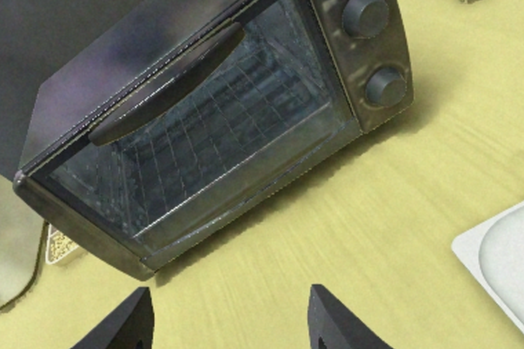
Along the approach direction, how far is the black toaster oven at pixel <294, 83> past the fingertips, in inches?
10.9 inches
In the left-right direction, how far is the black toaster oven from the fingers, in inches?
right 2.3 inches
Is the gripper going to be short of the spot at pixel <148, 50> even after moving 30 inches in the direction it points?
no
